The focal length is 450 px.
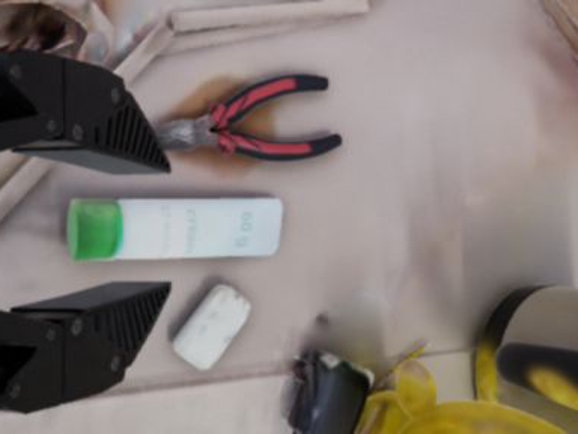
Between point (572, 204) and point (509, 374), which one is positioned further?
point (572, 204)

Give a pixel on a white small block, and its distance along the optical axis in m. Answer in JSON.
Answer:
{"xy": [200, 332], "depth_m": 0.273}

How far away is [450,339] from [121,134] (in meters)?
0.332

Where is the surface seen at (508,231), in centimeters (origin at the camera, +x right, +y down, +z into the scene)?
(21.2, 1.4, 43.1)

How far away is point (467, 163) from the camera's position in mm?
409

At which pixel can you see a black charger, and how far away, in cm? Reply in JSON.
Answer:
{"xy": [324, 397], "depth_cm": 29.2}

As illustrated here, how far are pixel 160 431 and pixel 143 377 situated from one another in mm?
34

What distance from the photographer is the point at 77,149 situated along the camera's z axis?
14.1 centimetres

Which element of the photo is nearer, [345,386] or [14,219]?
[14,219]

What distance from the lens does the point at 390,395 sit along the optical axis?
33.9 cm

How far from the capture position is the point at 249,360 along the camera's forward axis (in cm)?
30.5

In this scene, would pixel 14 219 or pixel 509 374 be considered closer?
pixel 14 219

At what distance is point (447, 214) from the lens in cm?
39.5

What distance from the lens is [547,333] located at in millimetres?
353

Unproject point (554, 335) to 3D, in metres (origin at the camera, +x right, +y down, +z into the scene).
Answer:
(0.209, 0.093, 0.348)

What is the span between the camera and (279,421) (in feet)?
1.015

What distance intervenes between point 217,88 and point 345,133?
0.105 metres

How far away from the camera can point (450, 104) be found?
403 millimetres

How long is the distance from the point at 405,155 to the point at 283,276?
149 mm
